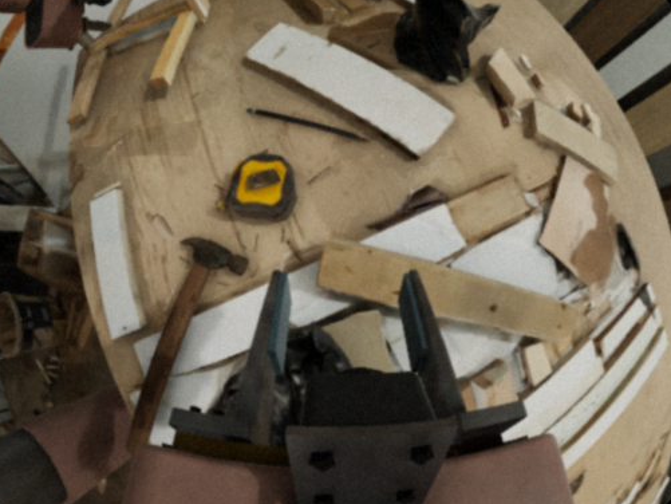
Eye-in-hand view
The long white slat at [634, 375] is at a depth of 11.8 inches.
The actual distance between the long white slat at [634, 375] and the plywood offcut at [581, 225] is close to 13.0 inches.
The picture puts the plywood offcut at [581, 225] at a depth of 13.7 inches.
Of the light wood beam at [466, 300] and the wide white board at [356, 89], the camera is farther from the wide white board.
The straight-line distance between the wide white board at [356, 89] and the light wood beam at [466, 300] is 12.2 inches.
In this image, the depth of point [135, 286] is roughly 13.0 inches.
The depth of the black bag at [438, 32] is 12.1 inches.
